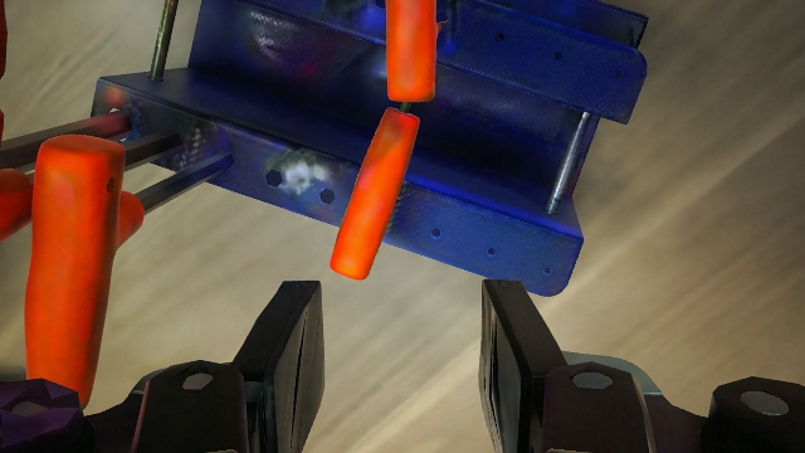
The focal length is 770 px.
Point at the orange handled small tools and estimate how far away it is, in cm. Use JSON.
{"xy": [408, 29], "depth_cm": 21.4}
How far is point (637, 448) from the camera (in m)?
0.079
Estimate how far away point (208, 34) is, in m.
0.361
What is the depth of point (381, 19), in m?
0.270
